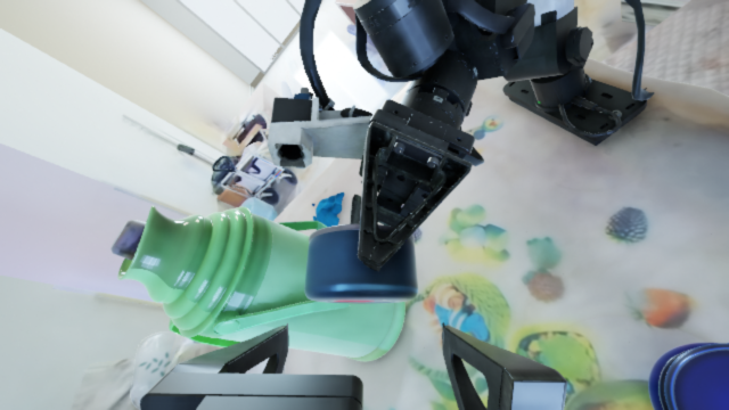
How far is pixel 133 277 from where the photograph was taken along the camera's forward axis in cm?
26.6

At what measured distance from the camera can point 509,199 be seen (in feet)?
1.415

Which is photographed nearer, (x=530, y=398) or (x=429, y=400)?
(x=530, y=398)

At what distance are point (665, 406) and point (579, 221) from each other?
0.247 m

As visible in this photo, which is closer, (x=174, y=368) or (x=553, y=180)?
(x=174, y=368)

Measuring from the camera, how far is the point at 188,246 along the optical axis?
0.898 feet

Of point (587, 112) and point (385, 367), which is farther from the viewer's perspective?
point (385, 367)

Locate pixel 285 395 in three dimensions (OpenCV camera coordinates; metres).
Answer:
(-0.024, 0.057, 0.082)

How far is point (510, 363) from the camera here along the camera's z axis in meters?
0.100

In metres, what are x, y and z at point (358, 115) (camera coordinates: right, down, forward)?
(-0.005, -0.073, 0.225)

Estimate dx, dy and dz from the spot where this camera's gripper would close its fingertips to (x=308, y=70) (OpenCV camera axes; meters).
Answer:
(-0.043, -0.182, 0.042)

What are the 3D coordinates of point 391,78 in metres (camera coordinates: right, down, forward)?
(0.022, -0.104, 0.225)

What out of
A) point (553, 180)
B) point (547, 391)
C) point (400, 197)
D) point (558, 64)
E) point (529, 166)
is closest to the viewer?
point (547, 391)

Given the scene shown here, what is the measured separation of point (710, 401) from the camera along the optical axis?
0.132 meters

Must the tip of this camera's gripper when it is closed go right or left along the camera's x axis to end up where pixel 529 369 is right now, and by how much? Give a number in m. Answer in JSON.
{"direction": "right", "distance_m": 0.057}

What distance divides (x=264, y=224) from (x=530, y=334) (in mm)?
354

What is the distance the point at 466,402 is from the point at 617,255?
1.018 feet

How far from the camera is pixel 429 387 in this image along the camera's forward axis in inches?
15.30

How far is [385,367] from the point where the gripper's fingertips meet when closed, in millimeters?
336

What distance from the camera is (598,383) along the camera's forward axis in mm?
285

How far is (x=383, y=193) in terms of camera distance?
244 mm

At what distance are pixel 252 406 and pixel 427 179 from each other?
131 mm

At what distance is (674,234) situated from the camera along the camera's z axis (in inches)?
11.66

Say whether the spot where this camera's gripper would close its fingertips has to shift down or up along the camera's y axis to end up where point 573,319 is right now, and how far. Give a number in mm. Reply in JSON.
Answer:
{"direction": "down", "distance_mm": 54}

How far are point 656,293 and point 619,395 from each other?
0.111 meters

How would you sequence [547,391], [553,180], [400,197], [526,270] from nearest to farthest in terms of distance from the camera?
[547,391]
[400,197]
[526,270]
[553,180]

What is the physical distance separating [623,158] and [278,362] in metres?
0.459
